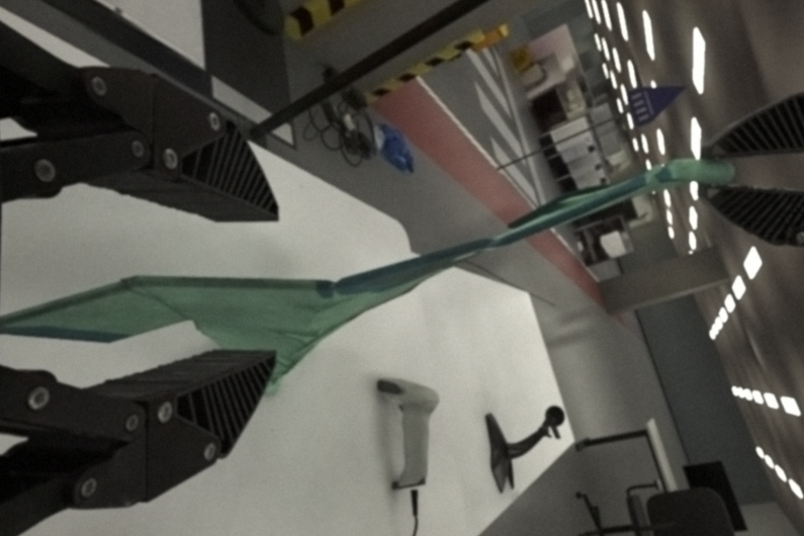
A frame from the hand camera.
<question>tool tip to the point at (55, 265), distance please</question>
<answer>31 cm</answer>
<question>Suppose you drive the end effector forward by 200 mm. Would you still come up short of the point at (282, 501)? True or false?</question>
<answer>true</answer>
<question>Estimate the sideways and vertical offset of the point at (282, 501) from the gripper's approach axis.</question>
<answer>left by 13 cm; down by 23 cm</answer>
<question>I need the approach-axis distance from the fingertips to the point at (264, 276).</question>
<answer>39 cm</answer>
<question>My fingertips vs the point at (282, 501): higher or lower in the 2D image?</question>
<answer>higher</answer>
